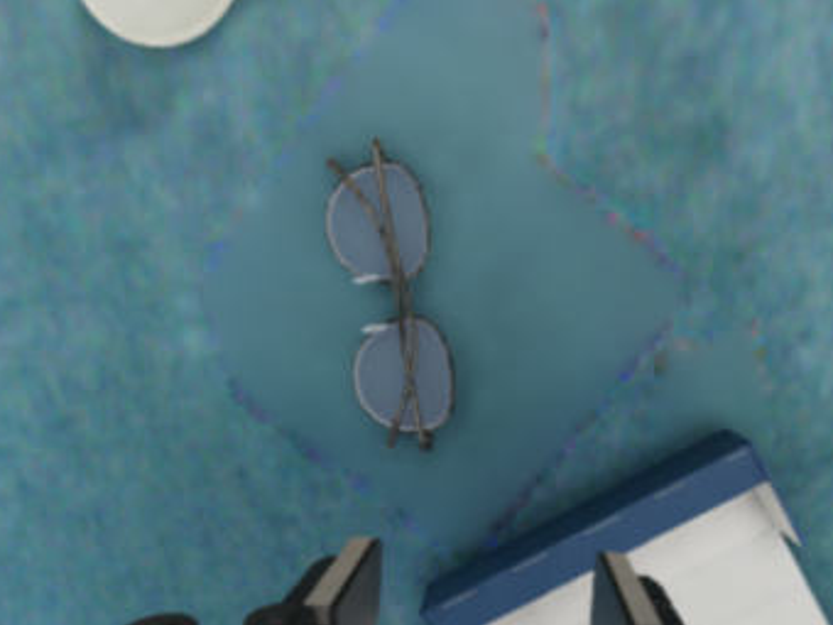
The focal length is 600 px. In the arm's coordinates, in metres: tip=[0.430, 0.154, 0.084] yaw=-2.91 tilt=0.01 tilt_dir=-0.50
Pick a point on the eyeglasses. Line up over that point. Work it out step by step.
Eyeglasses: pixel (378, 248)
Going straight down, the gripper lands at: (498, 461)
Offset right in the image: about -0.058 m
Offset up in the image: about 0.092 m
Image right, in the arm's axes = (cos(yaw), sin(yaw)) = (cos(-2.91), sin(-2.91)) = (-0.973, -0.230)
Image up, in the arm's axes = (-sin(yaw), cos(yaw)) = (0.230, -0.973)
Move = offset right * image right + offset up * image up = -0.058 * (-0.973, -0.230) + 0.092 * (0.230, -0.973) = (0.078, -0.076) m
Goal = tip + move = (0.430, 0.154) + (0.078, -0.076) = (0.508, 0.078) m
Length of the move = sqrt(0.078^2 + (-0.076)^2) = 0.109 m
Already lined up (within 0.02 m)? 0.109 >= 0.02, so no
